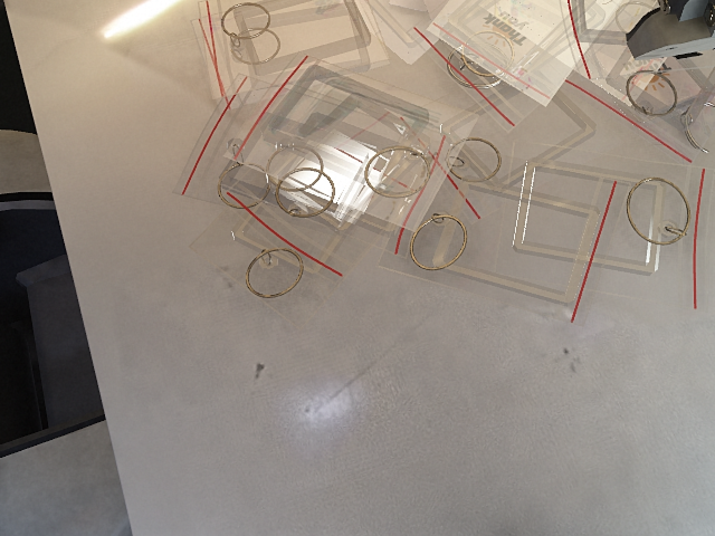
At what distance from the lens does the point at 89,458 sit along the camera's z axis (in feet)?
2.328

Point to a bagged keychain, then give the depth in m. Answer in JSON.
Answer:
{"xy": [310, 121], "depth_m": 0.328}

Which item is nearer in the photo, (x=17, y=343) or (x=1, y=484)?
(x=1, y=484)

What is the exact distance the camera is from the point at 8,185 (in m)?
0.850

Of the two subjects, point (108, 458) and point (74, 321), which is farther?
point (74, 321)

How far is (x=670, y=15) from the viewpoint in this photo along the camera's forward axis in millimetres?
299

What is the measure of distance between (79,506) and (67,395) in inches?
7.69

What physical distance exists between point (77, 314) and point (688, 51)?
0.761m

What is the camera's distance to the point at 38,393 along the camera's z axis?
3.191ft

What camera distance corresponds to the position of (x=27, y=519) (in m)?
0.677

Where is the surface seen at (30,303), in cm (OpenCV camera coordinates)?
(-39.4, 4.2, 91.9)

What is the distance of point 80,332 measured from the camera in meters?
0.893

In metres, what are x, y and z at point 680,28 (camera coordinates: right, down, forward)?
(0.126, -0.093, 0.296)

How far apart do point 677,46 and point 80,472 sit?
0.619 meters

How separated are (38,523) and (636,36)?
629 millimetres

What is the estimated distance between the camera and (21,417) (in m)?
0.856

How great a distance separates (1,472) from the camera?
0.690 metres

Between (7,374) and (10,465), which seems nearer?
(10,465)
